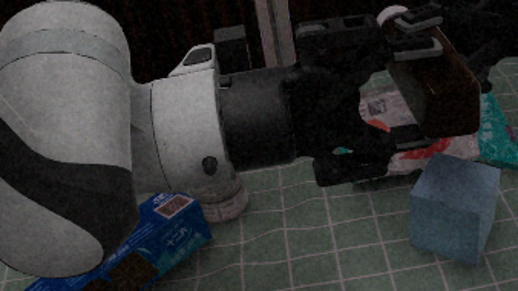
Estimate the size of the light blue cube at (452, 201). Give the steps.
Real size ≈ 10.0 cm
Edge pixels: (436, 254), (466, 159)
Apparent size = √((466 − 436)² + (254 − 159)²) = 100 px
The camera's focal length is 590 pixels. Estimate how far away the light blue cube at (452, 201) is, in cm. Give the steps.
Distance = focal length × real size ÷ apparent size = 590 × 10.0 ÷ 100 = 59.0 cm
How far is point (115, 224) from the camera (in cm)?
30.7
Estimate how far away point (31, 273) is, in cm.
31.2
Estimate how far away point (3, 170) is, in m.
0.247
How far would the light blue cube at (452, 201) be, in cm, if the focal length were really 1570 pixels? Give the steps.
Distance = focal length × real size ÷ apparent size = 1570 × 10.0 ÷ 100 = 157.0 cm
